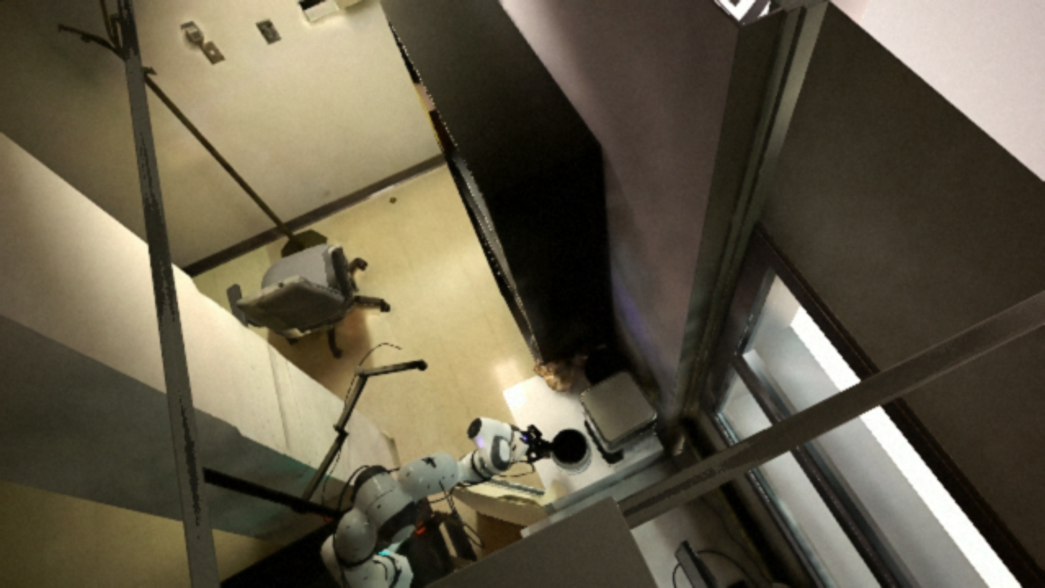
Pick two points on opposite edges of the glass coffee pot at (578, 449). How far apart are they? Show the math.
True size: about 16.2 cm
Opposite edges: (557, 432), (577, 473)
Size in pixels = sqrt((577 - 557)^2 + (473 - 432)^2) = 46 px
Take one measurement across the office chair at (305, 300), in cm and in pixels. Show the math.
True size: about 66.7 cm
Opposite edges: (283, 258), (337, 359)
Size in pixels = sqrt((337 - 283)^2 + (359 - 258)^2) = 115 px
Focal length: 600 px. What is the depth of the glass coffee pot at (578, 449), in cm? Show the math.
Depth = focal length * true size / size in pixels = 600 * 16.2 / 46 = 211.3 cm
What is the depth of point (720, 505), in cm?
225.4
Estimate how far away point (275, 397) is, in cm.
213.1
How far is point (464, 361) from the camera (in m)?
3.463
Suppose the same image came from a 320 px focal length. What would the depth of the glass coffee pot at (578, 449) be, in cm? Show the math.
Depth = focal length * true size / size in pixels = 320 * 16.2 / 46 = 112.7 cm
